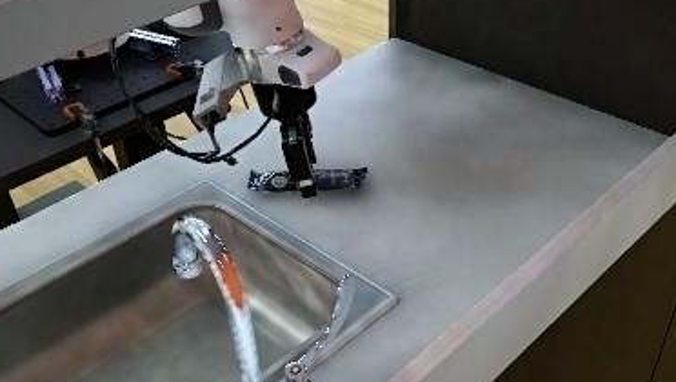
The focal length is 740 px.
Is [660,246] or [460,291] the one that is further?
[660,246]

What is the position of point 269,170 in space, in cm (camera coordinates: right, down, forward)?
(-9.7, -2.9, 106.5)

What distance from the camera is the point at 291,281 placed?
0.94 meters

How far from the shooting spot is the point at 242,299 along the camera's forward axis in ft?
1.84

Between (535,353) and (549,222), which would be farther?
(549,222)

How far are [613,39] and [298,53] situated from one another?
502 millimetres

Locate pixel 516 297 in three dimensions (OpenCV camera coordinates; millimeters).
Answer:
(170, 101, 693)

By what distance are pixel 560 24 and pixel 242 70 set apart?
52.3cm

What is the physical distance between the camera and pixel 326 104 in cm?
121.1

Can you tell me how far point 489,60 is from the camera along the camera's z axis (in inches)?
49.94

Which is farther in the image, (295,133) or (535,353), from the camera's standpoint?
(295,133)

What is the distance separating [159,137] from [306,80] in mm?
181

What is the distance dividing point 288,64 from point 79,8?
1.923 ft

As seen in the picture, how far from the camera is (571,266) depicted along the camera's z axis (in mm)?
769

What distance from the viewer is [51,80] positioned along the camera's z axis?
3.911ft

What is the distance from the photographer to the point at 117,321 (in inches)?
38.06

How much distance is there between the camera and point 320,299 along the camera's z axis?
0.90 meters
